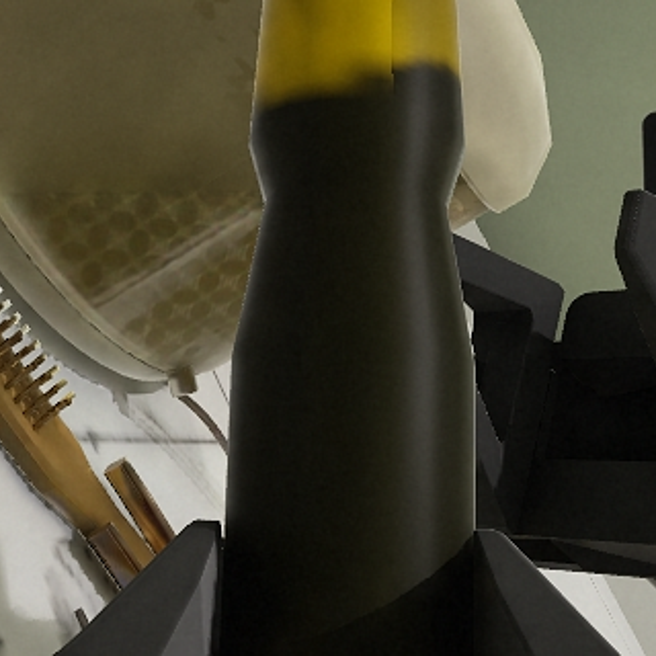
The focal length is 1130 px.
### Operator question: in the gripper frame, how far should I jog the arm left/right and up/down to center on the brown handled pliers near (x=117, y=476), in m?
left: 0.107, down: 0.246

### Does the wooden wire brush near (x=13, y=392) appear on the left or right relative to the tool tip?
left

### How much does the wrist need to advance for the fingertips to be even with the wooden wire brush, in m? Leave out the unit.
0.340

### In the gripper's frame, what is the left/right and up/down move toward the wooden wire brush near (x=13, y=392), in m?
left: 0.150, down: 0.196

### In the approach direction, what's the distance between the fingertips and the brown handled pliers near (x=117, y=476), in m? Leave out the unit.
0.347

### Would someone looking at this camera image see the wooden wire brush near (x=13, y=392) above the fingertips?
yes

